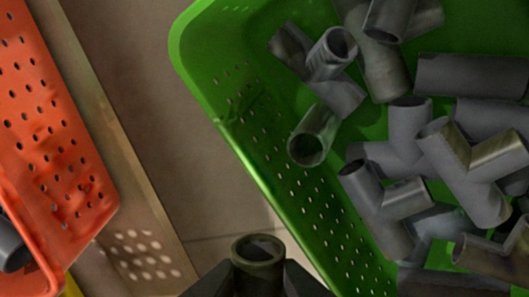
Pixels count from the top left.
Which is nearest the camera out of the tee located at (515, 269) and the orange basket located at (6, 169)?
the orange basket

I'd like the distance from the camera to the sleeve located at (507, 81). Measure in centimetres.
~21.9 centimetres

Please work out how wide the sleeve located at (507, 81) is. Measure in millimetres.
~23 millimetres

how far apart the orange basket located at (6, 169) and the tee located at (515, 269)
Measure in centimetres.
~27.9 centimetres

